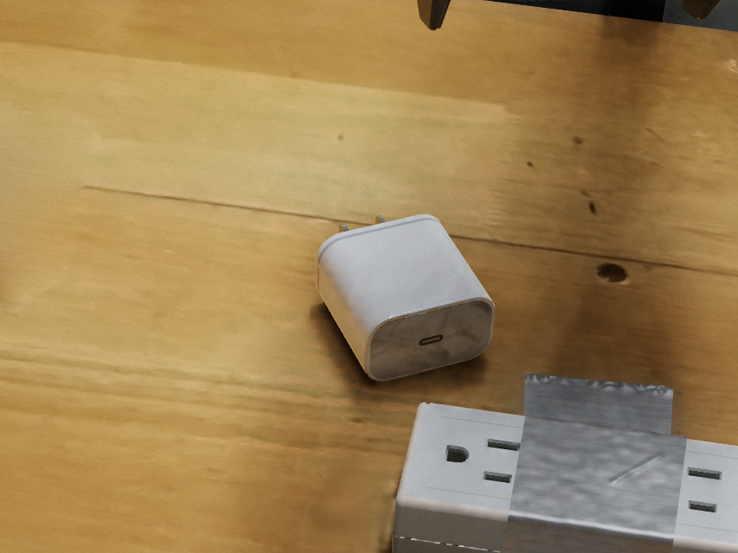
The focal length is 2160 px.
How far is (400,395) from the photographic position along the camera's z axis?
656 mm

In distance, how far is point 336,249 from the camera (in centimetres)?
66.6

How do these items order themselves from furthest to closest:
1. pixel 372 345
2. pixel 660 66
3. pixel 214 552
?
pixel 660 66, pixel 372 345, pixel 214 552

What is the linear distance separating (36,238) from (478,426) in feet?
0.586

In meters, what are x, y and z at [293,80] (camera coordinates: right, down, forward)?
(-0.027, -0.070, 0.777)

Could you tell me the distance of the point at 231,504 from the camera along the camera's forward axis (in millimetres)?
619

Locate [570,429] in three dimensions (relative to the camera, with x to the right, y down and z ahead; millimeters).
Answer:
(57, 43, 607)

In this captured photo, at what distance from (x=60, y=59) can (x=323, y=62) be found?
0.095 meters

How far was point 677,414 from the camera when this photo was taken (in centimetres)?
65.4

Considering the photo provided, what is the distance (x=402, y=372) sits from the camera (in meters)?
0.659

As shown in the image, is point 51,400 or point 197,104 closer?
point 51,400

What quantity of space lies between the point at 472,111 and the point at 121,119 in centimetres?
12.4

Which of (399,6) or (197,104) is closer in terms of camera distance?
(197,104)

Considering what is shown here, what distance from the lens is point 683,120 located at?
0.768m

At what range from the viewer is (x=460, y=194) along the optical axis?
731mm

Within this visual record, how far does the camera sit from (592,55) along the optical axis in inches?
31.35

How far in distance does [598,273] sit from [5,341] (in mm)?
191
